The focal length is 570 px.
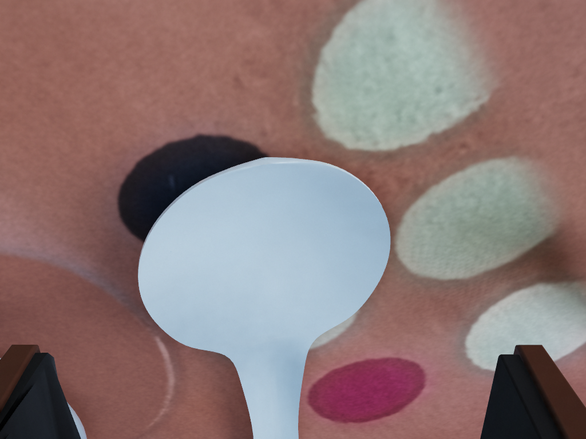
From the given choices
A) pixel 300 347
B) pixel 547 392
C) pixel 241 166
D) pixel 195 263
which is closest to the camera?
pixel 547 392

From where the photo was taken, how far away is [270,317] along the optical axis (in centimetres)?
14.6

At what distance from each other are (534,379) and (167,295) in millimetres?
78

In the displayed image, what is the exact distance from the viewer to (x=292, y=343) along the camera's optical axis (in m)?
0.151

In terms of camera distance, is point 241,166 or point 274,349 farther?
point 274,349

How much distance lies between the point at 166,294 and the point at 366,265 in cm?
4.7

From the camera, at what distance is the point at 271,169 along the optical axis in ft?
0.347

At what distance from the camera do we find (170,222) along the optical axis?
4.36 inches

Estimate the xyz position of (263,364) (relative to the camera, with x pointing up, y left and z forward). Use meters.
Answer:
(-0.041, 0.008, 0.160)

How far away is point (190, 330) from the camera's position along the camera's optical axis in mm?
138

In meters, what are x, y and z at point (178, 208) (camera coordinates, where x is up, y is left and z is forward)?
(0.002, 0.022, 0.108)

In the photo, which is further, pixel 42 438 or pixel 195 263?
pixel 195 263

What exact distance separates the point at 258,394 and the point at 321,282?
0.047 m

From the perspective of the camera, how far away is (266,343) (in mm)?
149

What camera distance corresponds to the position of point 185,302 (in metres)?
0.133

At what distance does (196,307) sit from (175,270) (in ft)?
0.048

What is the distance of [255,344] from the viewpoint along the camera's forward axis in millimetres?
148
